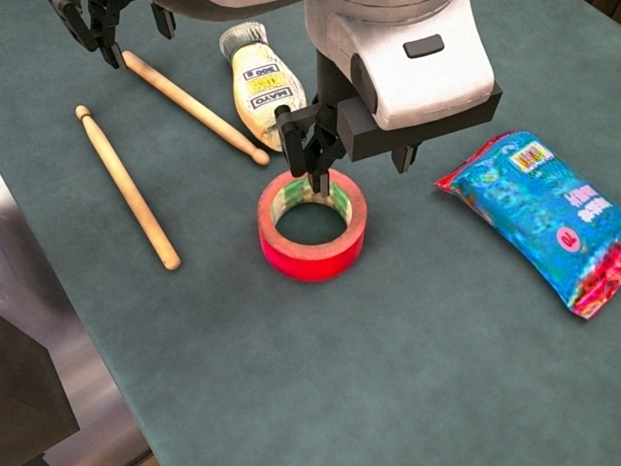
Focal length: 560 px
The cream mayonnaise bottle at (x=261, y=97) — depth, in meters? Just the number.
0.587
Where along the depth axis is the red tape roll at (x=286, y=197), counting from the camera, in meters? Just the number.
0.547
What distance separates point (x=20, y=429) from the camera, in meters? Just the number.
0.684
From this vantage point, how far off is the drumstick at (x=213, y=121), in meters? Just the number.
0.607
